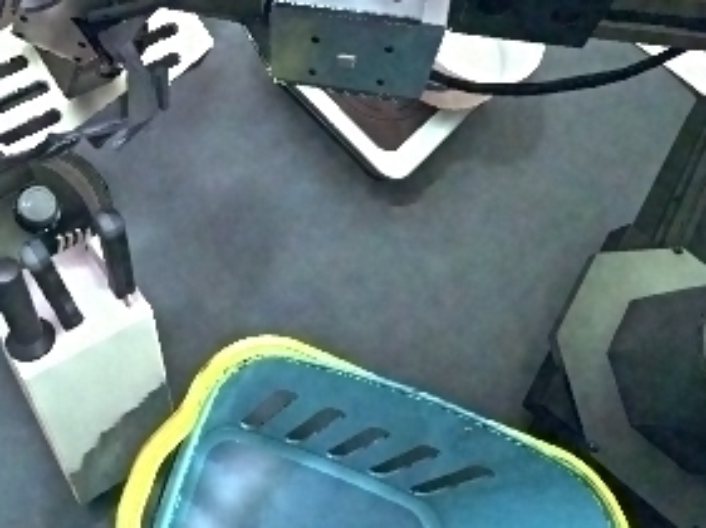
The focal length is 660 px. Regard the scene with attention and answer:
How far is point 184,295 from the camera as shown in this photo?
0.476m

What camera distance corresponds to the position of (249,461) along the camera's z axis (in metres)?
0.466

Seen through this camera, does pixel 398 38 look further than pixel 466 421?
No

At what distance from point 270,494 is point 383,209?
0.780 ft

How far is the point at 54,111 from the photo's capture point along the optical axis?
0.295 m

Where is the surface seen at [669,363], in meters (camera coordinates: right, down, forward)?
(0.201, 0.062, 0.528)

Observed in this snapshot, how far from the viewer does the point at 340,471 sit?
492mm

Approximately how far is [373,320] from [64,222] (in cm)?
24.6

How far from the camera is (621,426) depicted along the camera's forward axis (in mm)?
560

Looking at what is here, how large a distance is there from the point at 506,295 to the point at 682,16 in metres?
0.400

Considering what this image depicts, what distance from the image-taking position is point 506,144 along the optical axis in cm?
63.9

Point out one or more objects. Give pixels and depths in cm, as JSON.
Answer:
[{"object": "kitchen knife", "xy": [54, 290], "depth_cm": 28.8}, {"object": "dark utensil handle", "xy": [116, 257], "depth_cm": 29.7}]

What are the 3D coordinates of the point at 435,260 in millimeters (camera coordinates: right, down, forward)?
(59, -7, 575)

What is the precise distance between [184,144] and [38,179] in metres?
0.121

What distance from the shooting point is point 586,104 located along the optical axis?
692 millimetres

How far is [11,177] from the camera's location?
11.81 inches
